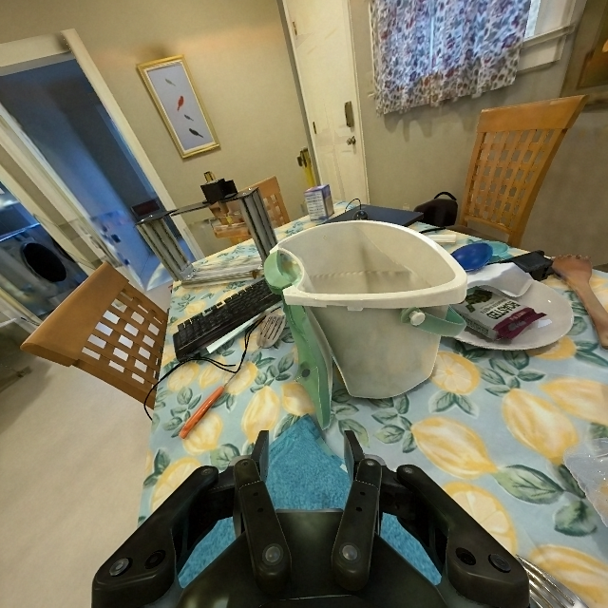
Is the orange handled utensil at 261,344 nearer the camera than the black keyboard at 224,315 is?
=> yes
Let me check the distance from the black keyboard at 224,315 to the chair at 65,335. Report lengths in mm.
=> around 348 millimetres
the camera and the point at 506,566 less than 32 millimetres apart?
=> no
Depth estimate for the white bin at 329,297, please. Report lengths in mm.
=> around 241 millimetres
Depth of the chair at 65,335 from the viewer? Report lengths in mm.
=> around 545 millimetres
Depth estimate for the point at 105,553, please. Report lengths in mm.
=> around 969 millimetres
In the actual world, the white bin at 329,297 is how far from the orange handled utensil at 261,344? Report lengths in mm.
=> around 353 millimetres
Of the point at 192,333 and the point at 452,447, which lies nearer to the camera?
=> the point at 452,447
